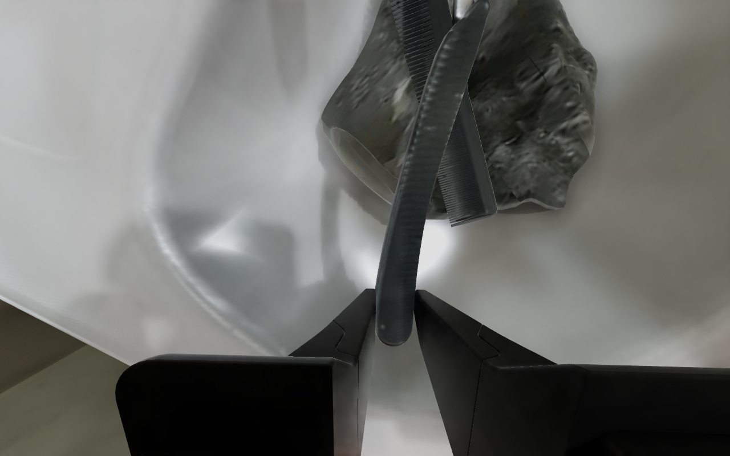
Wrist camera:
What's the range from the camera to the long black comb at column 475, row 203? Answer: 161 millimeters
Give the depth of the spot at column 478, row 160 relative to the camera. Answer: 157 millimeters
What's the distance to the long slim black utensil at column 471, row 16 from the camera position? Answer: 80 millimeters
If you measured from the camera, would the spot at column 280, row 340 or the spot at column 191, row 100 be closer? Answer: the spot at column 191, row 100
